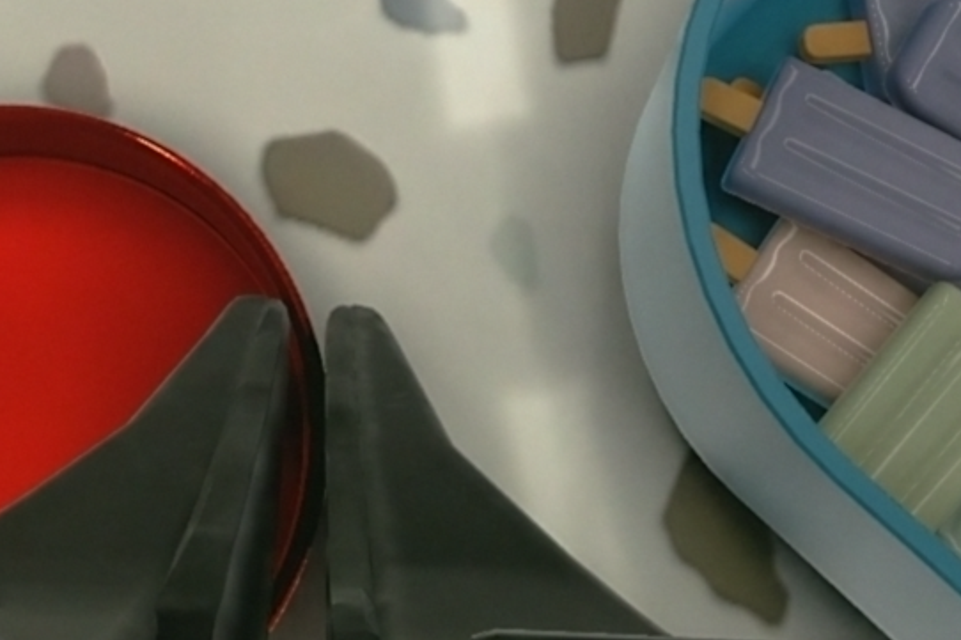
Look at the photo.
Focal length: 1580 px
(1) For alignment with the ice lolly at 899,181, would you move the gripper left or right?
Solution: Right.
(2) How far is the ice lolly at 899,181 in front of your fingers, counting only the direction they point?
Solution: 2.0 cm.
